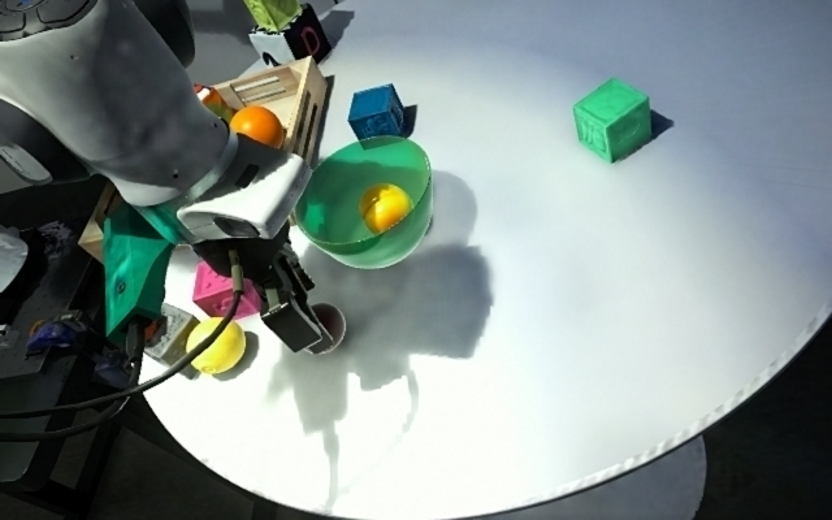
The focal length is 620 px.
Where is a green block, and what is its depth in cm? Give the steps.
Pixel: (603, 133)
Opposite edges: (581, 142), (647, 95)
Size in pixels = sqrt((647 - 581)^2 + (142 - 95)^2) = 81 px
Real size ≈ 8.6 cm
Distance = focal length * real size / size in pixels = 620 * 8.6 / 81 = 65.8 cm
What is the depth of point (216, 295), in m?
0.674
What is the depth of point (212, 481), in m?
1.857
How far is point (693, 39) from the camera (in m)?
0.720
